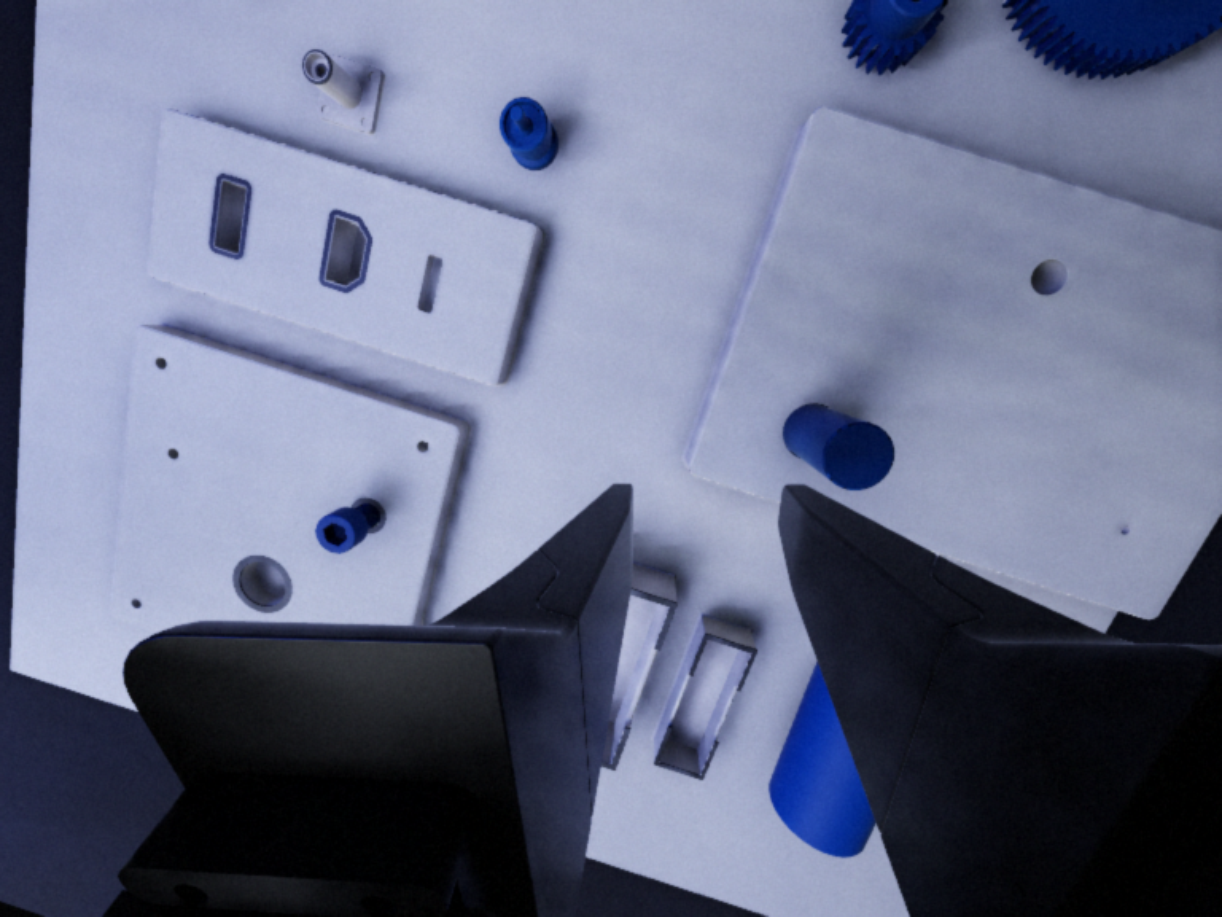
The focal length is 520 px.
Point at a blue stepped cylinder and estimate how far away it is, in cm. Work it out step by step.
Location: (524, 139)
Edge pixels: (508, 146), (550, 121)
Size in the image = √((550 - 508)² + (146 - 121)²) = 49 px
Real size ≈ 1.3 cm
Distance from the camera = focal length · real size / size in the image = 520 · 1.3 / 49 = 13.8 cm
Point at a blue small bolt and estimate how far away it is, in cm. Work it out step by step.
Location: (355, 526)
Edge pixels: (318, 542), (378, 512)
Size in the image = √((378 - 318)² + (542 - 512)²) = 67 px
Real size ≈ 2.1 cm
Distance from the camera = focal length · real size / size in the image = 520 · 2.1 / 67 = 16.3 cm
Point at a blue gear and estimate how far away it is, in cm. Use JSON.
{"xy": [896, 45], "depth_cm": 13.4}
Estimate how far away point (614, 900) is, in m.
0.22
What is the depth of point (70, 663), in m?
0.21
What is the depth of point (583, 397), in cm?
17.0
